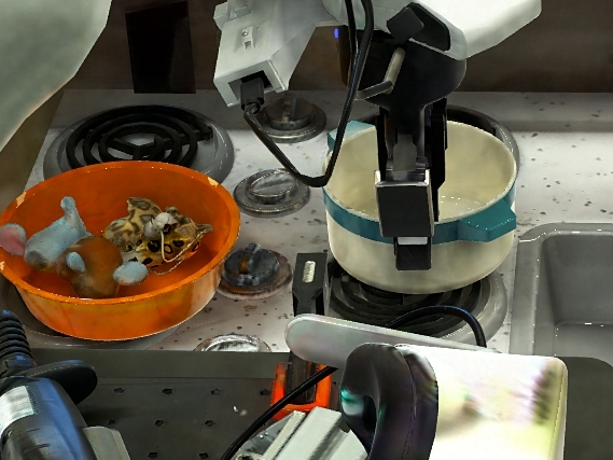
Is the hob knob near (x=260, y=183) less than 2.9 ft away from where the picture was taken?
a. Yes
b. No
b.
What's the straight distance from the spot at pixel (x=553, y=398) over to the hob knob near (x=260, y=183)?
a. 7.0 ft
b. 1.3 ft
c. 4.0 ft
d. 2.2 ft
d.
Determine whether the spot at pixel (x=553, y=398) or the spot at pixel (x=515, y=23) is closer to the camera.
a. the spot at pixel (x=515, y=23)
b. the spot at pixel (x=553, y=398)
b.
